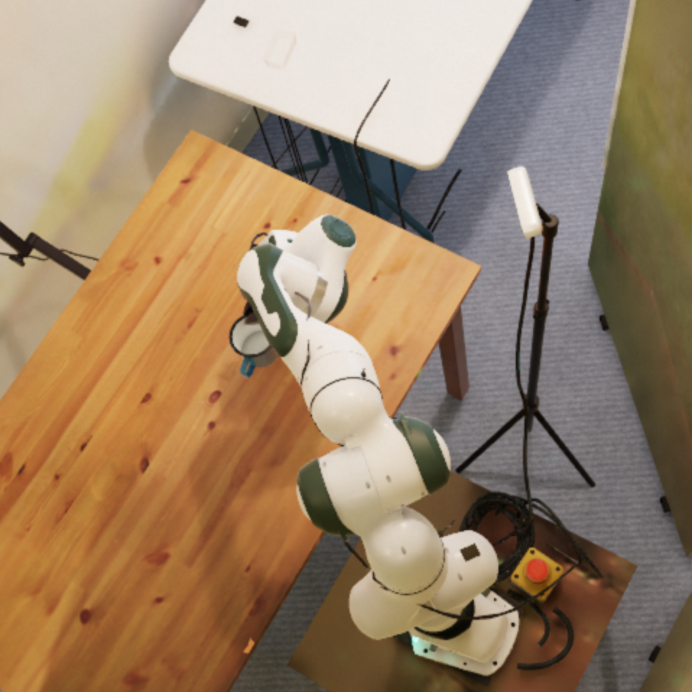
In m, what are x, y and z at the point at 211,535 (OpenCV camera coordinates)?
(-0.258, 0.363, 1.903)

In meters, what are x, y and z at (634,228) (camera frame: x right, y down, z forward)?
(0.620, -0.251, 2.139)

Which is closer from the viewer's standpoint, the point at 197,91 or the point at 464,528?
the point at 464,528

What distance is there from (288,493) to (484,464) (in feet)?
2.817

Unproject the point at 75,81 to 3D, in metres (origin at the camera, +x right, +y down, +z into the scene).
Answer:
(-0.617, -0.604, 2.274)

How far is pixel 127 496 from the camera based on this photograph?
1956 mm

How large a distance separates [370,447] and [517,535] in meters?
0.709

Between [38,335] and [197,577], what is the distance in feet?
3.277

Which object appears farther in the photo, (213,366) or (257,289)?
(213,366)

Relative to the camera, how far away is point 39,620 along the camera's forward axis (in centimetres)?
189.3

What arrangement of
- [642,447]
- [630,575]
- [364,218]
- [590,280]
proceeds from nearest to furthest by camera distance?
1. [630,575]
2. [364,218]
3. [642,447]
4. [590,280]

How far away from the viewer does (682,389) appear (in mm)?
2078

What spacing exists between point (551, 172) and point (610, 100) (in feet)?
0.970

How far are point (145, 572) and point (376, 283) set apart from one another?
2.398 feet

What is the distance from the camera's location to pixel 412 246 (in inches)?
80.96

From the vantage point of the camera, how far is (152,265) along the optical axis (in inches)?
83.96

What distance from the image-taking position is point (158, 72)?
8.306ft

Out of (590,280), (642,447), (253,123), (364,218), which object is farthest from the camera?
(253,123)

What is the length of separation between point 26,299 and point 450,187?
1234 mm

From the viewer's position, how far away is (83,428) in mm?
2022

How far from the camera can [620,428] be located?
2.603m

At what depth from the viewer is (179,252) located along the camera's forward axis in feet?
7.000

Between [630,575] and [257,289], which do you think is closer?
[257,289]
